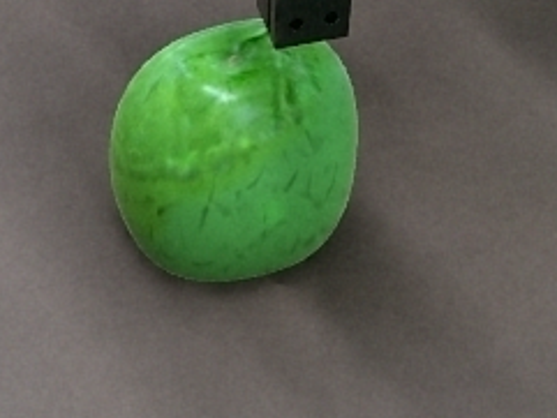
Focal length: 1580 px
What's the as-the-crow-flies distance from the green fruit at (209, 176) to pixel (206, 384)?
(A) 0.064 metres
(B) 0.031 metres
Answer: A
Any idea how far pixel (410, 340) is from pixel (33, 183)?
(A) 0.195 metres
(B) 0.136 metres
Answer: B
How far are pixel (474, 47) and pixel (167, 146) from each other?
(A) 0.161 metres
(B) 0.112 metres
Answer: A
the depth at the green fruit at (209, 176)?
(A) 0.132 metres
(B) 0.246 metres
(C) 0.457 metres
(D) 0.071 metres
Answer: C
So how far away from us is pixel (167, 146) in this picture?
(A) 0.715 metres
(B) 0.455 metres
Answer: B
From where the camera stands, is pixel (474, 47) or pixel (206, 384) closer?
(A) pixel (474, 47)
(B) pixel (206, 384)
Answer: B
